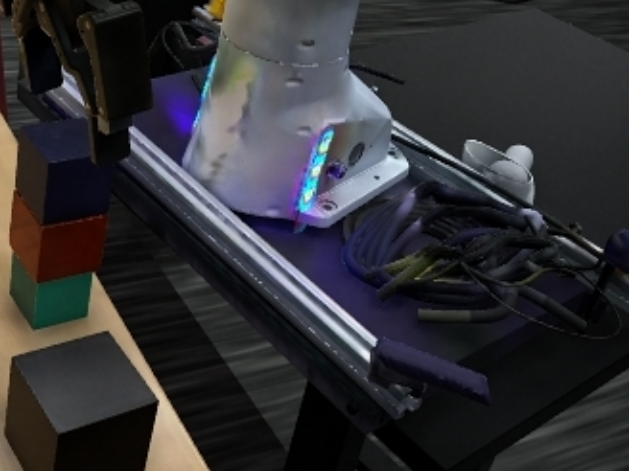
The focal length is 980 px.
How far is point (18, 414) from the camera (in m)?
0.59
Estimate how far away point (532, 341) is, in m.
0.82
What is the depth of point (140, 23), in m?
0.49
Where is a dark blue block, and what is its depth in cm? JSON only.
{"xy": [71, 177], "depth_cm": 64.5}
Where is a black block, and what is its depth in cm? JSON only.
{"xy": [108, 424], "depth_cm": 56.1}
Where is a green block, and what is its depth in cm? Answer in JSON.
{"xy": [52, 303], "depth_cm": 70.2}
